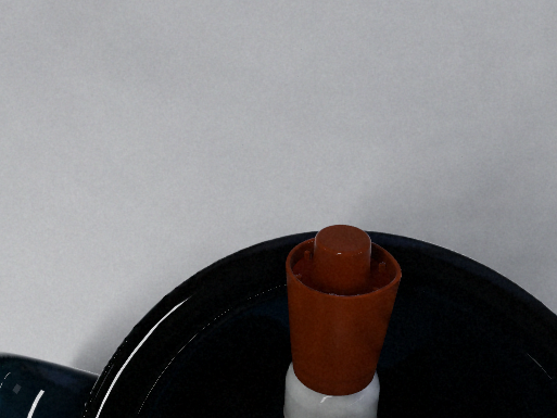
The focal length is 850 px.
Q1. Pixel (552, 393) nearer to the lens than pixel (237, 20)? Answer yes or no.
A1. Yes

Q2. Relative to the camera, is pixel (111, 57) nearer than pixel (477, 271)? Answer yes or no.
A2. No

Q3. From the camera, how far is pixel (135, 24)? Roughly is fine.
A3. 27 cm.

Q4. How far are pixel (477, 271) and pixel (135, 24) from each other? Roughly is fine.
A4. Roughly 16 cm in a straight line.

Q5. camera to pixel (325, 157) distance pls
Roughly is fine.
A5. 26 cm.

Q6. How far is pixel (171, 8) from me, looking through this camera? Roughly is fine.
A6. About 27 cm from the camera.

